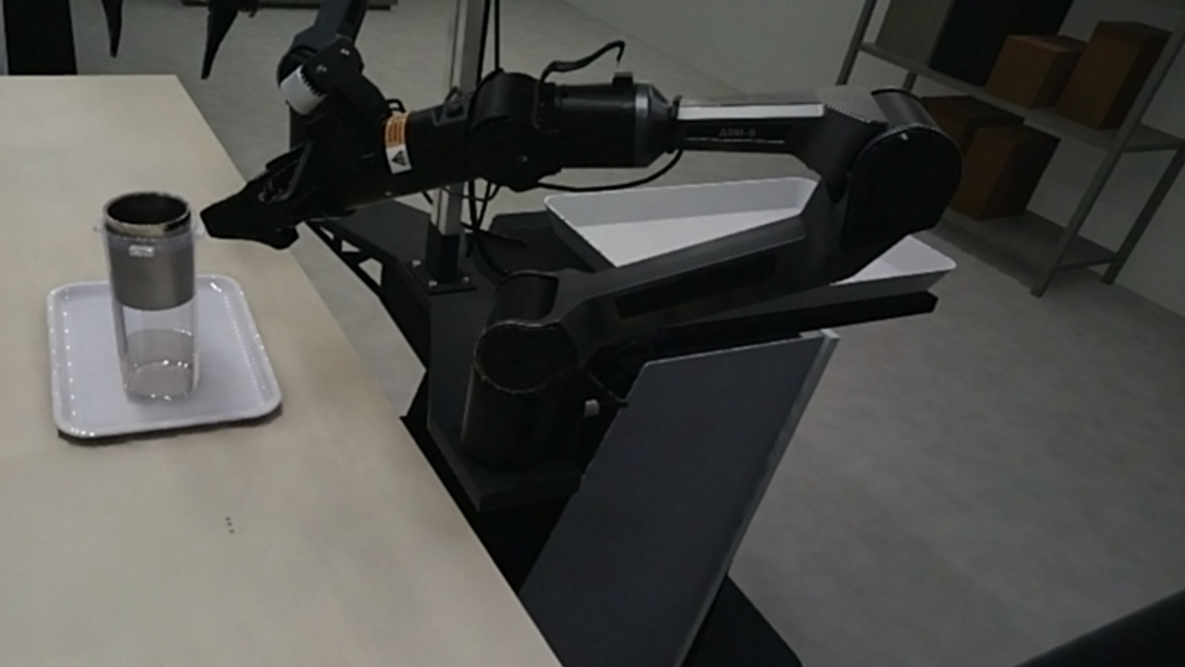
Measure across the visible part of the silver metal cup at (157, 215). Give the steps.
Actual span ≈ 6.8 cm
Opposite edges: (102, 215), (190, 215)
Span in pixels = 190 - 102 = 88 px
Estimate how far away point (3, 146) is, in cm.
125.5
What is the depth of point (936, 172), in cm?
55.0
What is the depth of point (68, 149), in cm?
127.4
